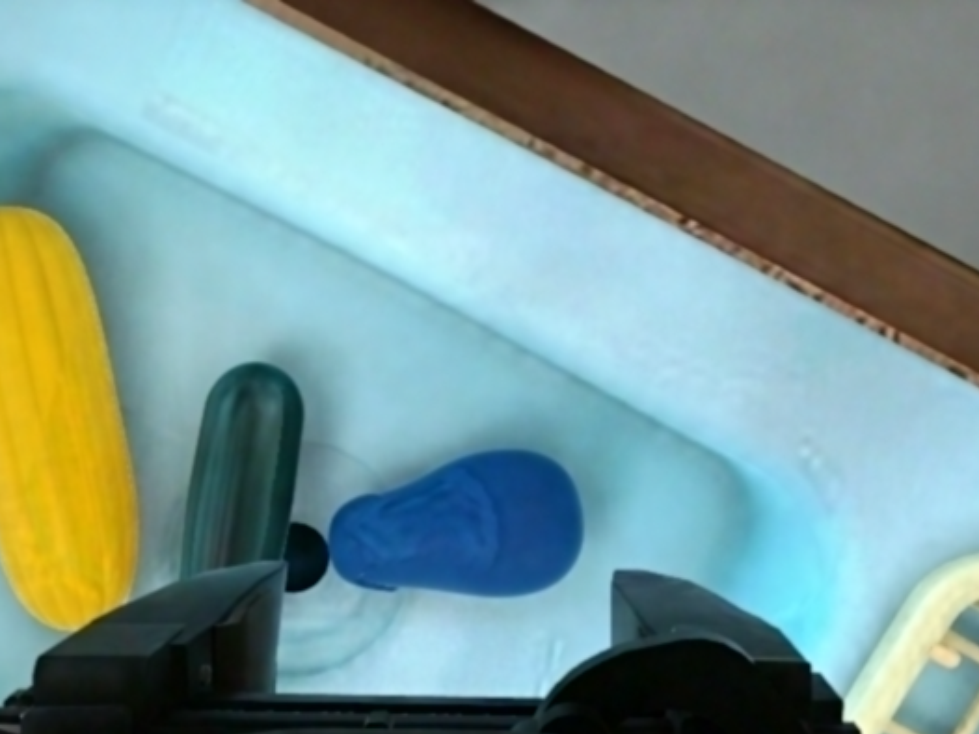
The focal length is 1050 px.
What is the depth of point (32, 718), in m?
0.115
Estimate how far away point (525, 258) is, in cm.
19.7
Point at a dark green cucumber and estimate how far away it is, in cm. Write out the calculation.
Location: (257, 414)
Edges: (191, 466), (295, 481)
Size in the image = sqrt((295 - 191)^2 + (481 - 466)^2) = 105 px
Real size ≈ 2.3 cm
Distance = focal length * real size / size in the image = 1050 * 2.3 / 105 = 23.0 cm
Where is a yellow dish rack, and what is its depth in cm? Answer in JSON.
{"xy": [933, 619], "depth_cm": 19.4}
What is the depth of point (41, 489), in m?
0.230
